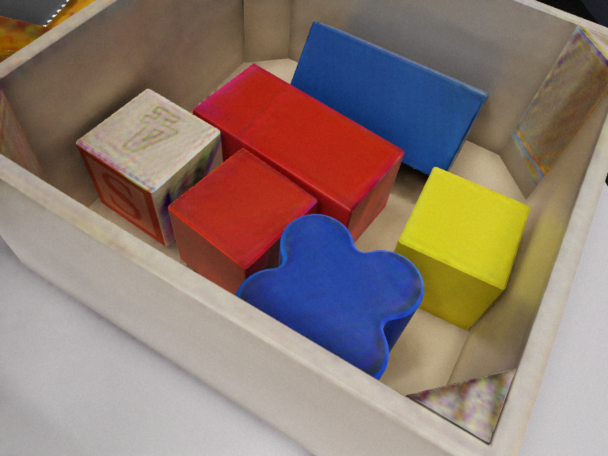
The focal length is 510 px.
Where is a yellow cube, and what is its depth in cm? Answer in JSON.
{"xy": [483, 233], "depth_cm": 13.6}
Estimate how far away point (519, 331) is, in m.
0.10
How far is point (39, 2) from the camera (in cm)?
19.3
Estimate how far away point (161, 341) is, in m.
0.13
